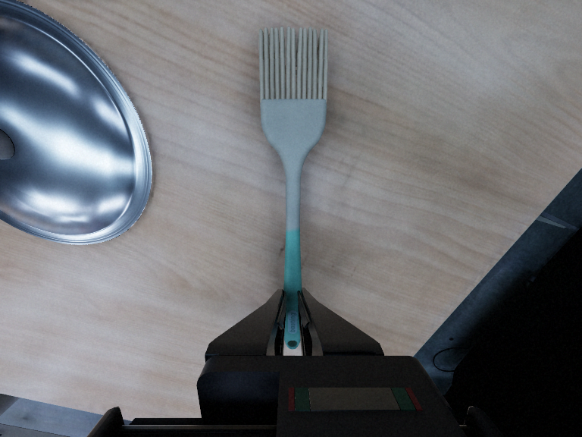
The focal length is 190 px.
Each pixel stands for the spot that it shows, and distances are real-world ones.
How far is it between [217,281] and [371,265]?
5.15 inches

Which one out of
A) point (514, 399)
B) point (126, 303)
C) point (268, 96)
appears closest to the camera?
point (268, 96)

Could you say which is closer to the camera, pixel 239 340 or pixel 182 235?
pixel 239 340

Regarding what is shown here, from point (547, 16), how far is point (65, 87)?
0.868 ft

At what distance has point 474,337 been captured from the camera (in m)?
1.01

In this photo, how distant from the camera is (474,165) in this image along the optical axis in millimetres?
128

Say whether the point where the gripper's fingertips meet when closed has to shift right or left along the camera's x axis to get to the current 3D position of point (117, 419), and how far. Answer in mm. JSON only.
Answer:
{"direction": "left", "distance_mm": 46}

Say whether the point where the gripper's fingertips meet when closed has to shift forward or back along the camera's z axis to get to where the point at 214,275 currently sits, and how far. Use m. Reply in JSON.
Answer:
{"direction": "forward", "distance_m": 0.020}

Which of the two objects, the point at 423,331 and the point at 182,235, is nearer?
the point at 182,235

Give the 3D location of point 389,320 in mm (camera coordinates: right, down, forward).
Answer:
(92, 95, 177)

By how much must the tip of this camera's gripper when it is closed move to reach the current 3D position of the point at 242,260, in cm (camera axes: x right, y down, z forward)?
(-4.1, -2.5, 1.5)

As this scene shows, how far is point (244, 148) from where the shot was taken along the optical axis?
0.413 ft

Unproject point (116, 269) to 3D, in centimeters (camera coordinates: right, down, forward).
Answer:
(-14.8, 4.3, 16.0)

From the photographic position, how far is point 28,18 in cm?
10.2

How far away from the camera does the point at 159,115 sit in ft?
0.39

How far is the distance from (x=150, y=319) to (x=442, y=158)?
0.28 meters

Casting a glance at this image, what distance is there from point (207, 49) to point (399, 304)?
235mm

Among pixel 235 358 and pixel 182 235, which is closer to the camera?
pixel 235 358

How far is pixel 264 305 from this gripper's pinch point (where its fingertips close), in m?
0.04

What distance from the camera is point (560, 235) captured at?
0.81 meters

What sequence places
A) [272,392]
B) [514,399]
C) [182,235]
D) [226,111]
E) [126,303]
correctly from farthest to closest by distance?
[514,399]
[126,303]
[182,235]
[226,111]
[272,392]

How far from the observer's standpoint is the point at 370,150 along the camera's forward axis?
0.13m

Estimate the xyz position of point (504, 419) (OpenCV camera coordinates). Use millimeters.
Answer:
(835, 784, 740)

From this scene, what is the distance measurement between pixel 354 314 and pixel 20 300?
30.6 cm

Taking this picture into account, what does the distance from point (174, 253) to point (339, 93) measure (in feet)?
0.55

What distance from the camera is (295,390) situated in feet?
0.17

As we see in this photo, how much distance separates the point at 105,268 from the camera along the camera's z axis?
160 mm
